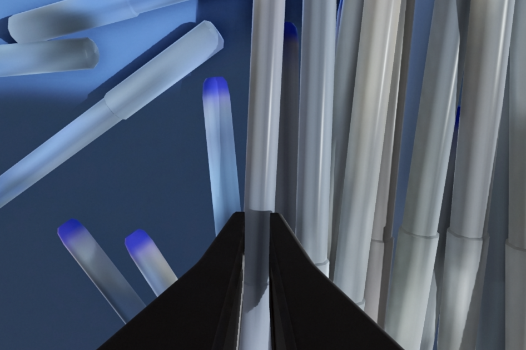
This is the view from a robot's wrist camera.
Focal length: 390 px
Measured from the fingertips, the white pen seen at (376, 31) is 2.5 inches away.
